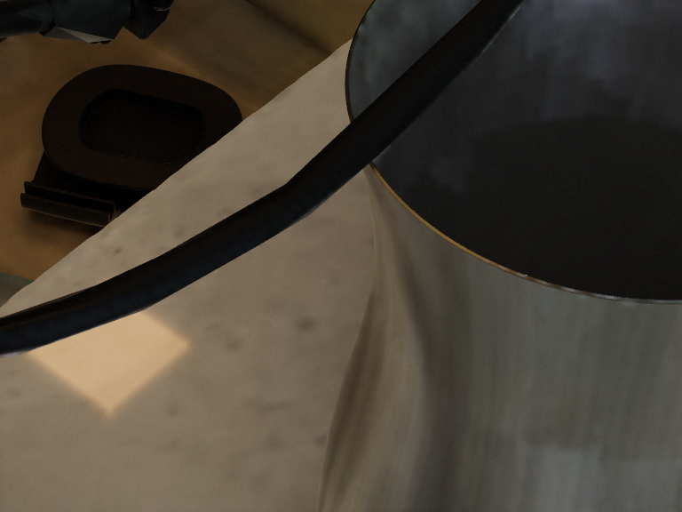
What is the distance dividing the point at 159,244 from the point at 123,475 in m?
0.07

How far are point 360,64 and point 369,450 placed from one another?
2.50 inches

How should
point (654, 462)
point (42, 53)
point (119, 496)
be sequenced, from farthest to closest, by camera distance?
point (42, 53), point (119, 496), point (654, 462)

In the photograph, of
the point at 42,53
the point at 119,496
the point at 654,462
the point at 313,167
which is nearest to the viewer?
the point at 313,167

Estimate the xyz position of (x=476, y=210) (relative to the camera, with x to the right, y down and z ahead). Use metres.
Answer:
(0.022, -0.008, 0.384)

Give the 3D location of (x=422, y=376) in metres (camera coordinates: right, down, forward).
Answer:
(0.012, 0.017, 0.335)

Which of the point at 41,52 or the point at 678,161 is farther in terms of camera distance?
the point at 41,52

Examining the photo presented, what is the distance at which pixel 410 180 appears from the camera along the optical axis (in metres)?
0.36

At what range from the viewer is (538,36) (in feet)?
1.18

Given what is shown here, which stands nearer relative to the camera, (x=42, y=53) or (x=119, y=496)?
(x=119, y=496)

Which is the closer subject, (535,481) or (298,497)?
(535,481)

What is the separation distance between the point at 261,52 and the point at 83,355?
0.31 m

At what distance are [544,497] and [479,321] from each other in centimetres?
3.6

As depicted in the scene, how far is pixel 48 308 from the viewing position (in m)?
0.30

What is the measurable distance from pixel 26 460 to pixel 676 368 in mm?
201

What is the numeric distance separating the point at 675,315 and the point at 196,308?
0.22m

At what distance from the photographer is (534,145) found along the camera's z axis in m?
0.38

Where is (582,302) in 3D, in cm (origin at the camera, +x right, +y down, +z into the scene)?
(3.1, 0.6, 29.7)

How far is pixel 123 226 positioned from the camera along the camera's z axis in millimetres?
522

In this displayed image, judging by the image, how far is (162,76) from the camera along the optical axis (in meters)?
0.76

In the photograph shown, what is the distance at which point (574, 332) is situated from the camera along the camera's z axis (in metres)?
0.30

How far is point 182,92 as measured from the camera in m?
0.75

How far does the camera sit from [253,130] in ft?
1.79
